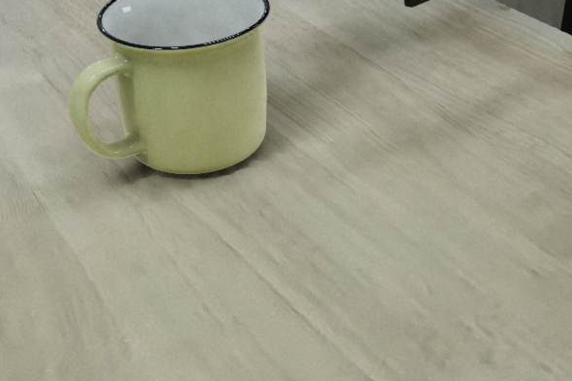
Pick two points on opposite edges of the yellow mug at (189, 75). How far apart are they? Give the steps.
Real size ≈ 10.3 cm
Opposite edges: (81, 72), (265, 78)
Apparent size = sqrt((265 - 81)^2 + (78 - 72)^2) = 184 px
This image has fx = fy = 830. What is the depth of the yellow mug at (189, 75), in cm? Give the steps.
Distance = focal length * real size / apparent size = 830 * 10.3 / 184 = 46.5 cm
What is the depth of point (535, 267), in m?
0.403
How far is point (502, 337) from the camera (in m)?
0.368
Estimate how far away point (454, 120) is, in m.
0.515
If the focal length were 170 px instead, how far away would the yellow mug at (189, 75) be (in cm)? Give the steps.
Distance = focal length * real size / apparent size = 170 * 10.3 / 184 = 9.5 cm
